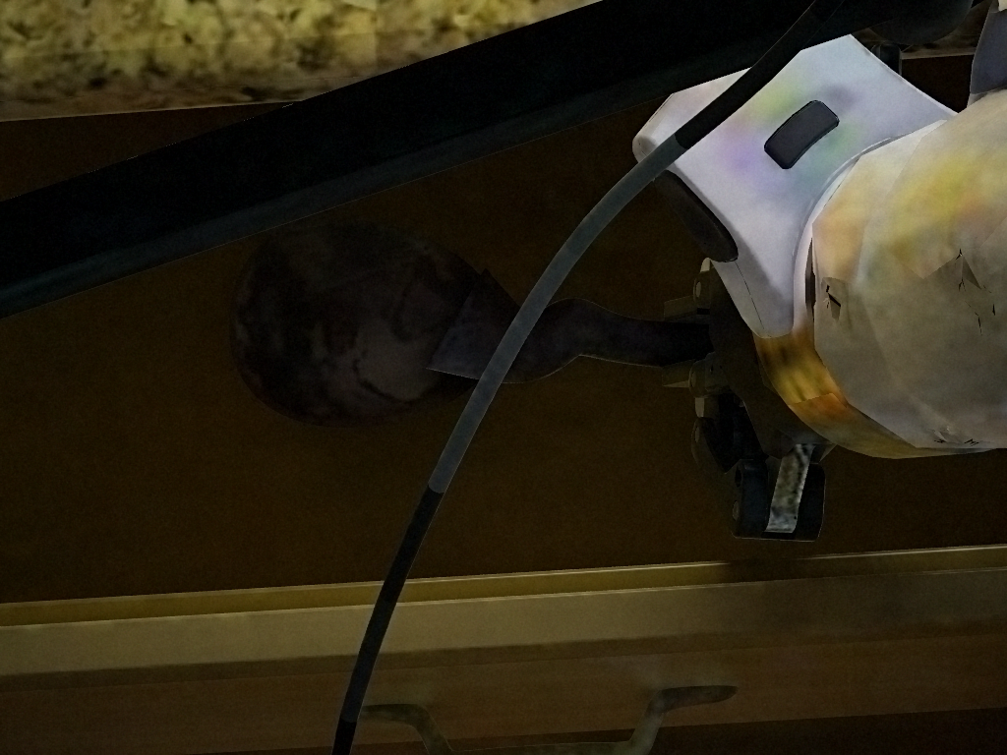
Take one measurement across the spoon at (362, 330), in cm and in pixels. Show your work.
Physical size ≈ 8.8 cm
Opposite edges: (242, 270), (472, 385)
Apparent size = √((472 − 242)² + (385 − 270)²) = 257 px
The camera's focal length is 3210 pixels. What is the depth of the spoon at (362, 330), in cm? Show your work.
Distance = focal length × physical size / apparent size = 3210 × 8.8 / 257 = 109.9 cm
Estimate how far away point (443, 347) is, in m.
1.063
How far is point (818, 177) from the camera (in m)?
0.864
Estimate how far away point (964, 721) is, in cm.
182.9
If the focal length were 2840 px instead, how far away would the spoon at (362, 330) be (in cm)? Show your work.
Distance = focal length × physical size / apparent size = 2840 × 8.8 / 257 = 97.2 cm
